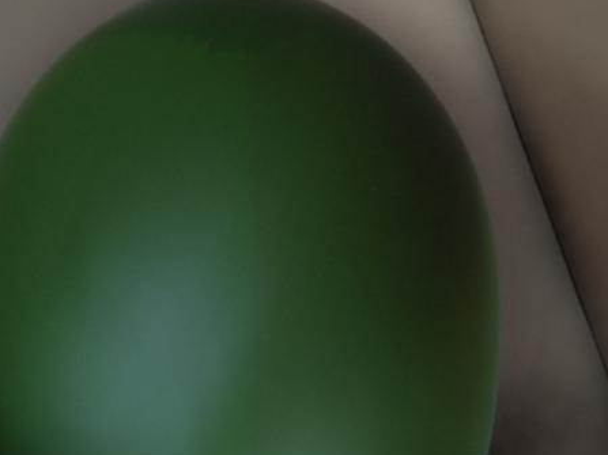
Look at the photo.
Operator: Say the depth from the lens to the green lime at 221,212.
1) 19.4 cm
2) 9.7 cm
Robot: 2
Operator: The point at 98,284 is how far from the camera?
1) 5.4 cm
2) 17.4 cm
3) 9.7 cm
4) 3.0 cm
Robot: 3
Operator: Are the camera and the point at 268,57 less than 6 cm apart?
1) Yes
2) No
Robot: 2
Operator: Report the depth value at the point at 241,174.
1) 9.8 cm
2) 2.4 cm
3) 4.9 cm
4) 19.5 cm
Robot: 1
